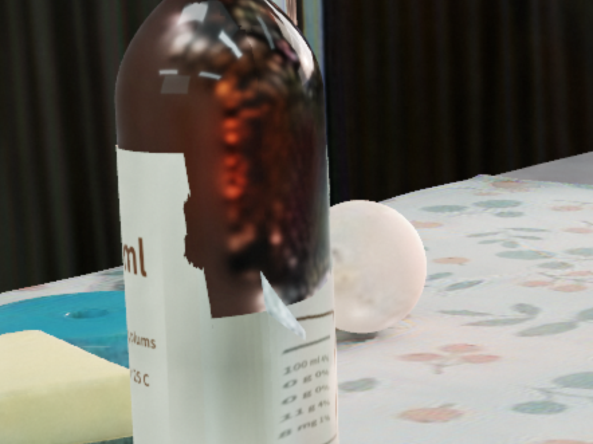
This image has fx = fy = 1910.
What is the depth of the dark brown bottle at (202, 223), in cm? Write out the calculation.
True size ≈ 6.3 cm
Edge pixels: (120, 227), (329, 218)
Apparent size = √((329 − 120)² + (227 − 218)²) = 209 px
Depth = focal length × true size / apparent size = 1910 × 6.3 / 209 = 57.6 cm
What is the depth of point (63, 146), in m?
1.233
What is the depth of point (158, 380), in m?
0.571
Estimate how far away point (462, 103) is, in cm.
167.1
